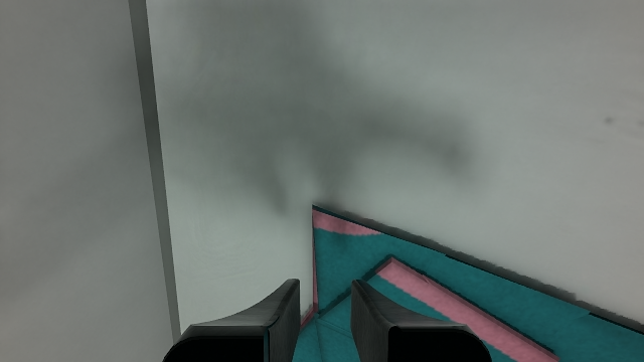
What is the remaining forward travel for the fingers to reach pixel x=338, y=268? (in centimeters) 3.5 centimetres
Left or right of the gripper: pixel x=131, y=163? left
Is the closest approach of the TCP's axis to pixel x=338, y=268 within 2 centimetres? yes
